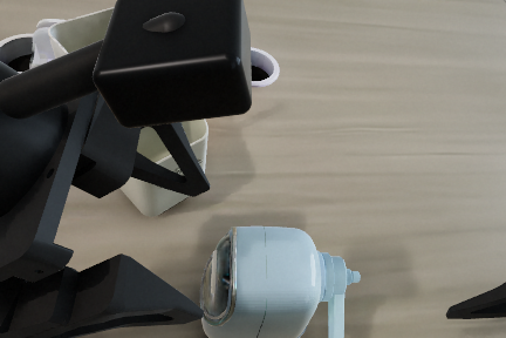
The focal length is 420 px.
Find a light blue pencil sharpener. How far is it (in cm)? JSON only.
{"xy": [248, 269], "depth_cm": 24.9}
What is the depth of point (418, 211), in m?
0.418
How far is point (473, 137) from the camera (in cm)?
50.6
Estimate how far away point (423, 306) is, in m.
0.355
